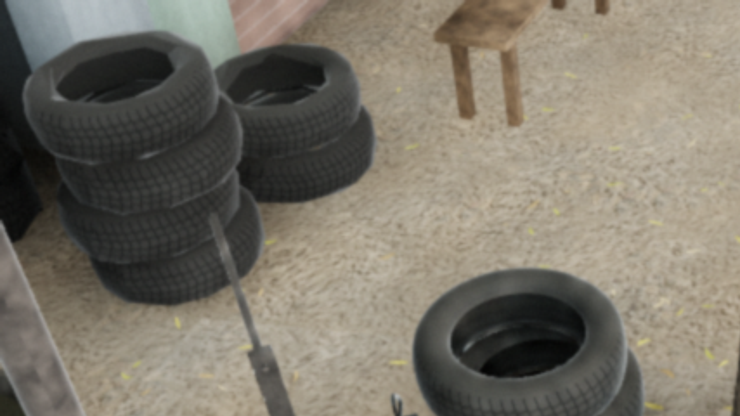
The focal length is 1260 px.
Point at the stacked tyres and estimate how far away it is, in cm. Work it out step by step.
Pixel: (491, 330)
Opposite edges: (434, 414), (627, 340)
Size in pixels = √((627 − 434)² + (414 − 340)²) = 207 px
Real size ≈ 55.7 cm
Distance from the camera = focal length × real size / size in pixels = 1260 × 55.7 / 207 = 339.0 cm
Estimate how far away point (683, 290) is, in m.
4.124
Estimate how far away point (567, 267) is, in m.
4.265
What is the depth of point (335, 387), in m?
3.883
